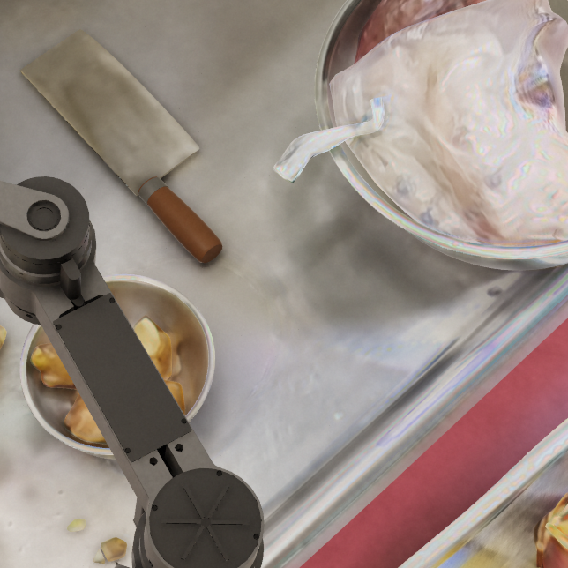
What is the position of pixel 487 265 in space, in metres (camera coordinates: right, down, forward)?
(0.188, -0.017, 1.855)

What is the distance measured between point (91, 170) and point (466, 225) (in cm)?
40.3

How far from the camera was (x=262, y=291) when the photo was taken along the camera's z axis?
1.904 m

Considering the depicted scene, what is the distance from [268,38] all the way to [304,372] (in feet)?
1.226

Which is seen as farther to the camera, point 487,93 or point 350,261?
point 350,261

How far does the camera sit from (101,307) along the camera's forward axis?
147.0cm

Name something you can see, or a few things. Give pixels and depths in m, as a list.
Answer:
- big steel basin (495,260): 1.818 m
- steel cleaver (123,102): 1.994 m

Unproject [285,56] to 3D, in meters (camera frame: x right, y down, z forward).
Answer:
(0.001, -0.229, 2.023)

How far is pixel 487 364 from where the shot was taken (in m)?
1.829

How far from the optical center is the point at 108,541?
5.865ft

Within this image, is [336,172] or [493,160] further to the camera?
[336,172]

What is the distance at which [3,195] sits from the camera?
1.440m

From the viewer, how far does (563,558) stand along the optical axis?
1.945 metres

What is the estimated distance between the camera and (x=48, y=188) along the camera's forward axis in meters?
1.450

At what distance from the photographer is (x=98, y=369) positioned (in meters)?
1.452

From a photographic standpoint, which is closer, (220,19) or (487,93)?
(487,93)

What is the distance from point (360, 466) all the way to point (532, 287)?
245 mm

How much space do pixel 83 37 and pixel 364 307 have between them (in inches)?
16.38
